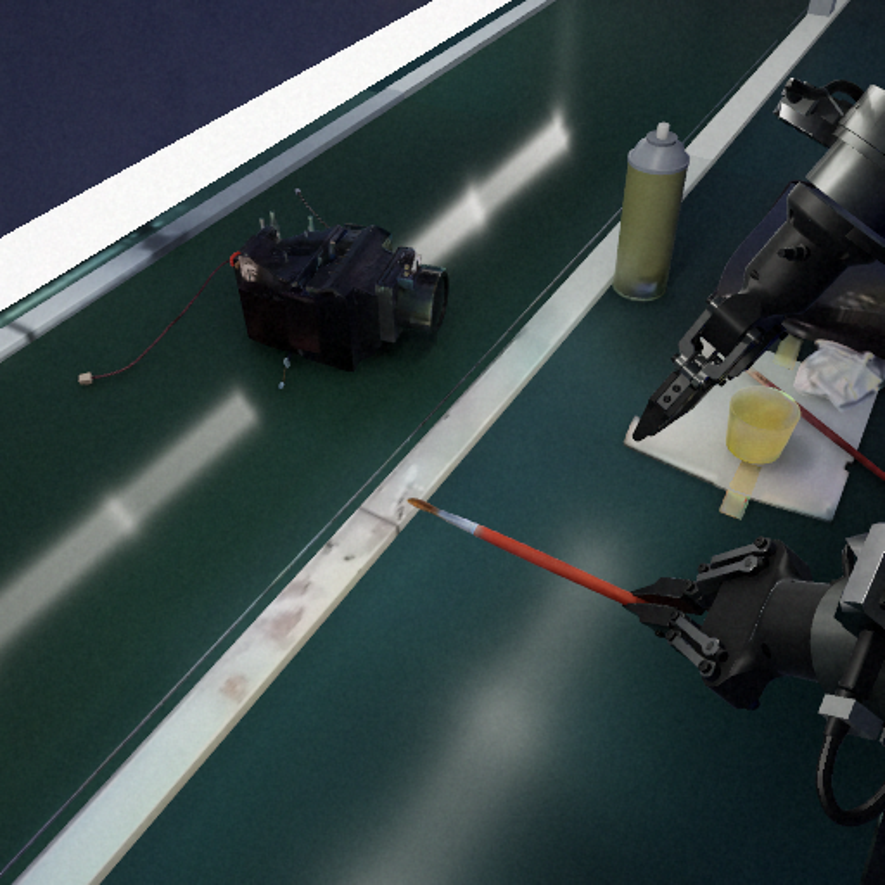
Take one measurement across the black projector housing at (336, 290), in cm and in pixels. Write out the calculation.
Real size ≈ 23.9 cm
Edge pixels: (229, 258), (442, 323)
Apparent size = √((442 - 229)² + (323 - 258)²) = 223 px
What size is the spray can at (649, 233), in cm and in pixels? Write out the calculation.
Real size ≈ 19.7 cm
Edge pixels: (641, 300), (663, 122)
Apparent size = √((663 - 641)² + (300 - 122)²) = 179 px
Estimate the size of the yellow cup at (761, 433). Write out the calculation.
Real size ≈ 7.3 cm
Edge pixels: (758, 463), (767, 387)
Apparent size = √((767 - 758)² + (463 - 387)²) = 77 px
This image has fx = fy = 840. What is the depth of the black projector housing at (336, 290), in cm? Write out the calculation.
Depth = focal length × real size / apparent size = 840 × 23.9 / 223 = 90.0 cm
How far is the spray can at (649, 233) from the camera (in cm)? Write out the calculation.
Depth = focal length × real size / apparent size = 840 × 19.7 / 179 = 92.4 cm
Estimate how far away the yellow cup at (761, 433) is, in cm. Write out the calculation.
Depth = focal length × real size / apparent size = 840 × 7.3 / 77 = 79.6 cm
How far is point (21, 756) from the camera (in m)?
0.607
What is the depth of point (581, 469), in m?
0.788
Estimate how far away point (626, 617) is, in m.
0.670
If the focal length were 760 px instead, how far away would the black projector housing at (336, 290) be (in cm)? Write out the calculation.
Depth = focal length × real size / apparent size = 760 × 23.9 / 223 = 81.5 cm
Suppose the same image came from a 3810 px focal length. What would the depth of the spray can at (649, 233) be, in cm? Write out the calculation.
Depth = focal length × real size / apparent size = 3810 × 19.7 / 179 = 419.3 cm
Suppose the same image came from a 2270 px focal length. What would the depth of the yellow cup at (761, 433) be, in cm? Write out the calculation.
Depth = focal length × real size / apparent size = 2270 × 7.3 / 77 = 215.2 cm
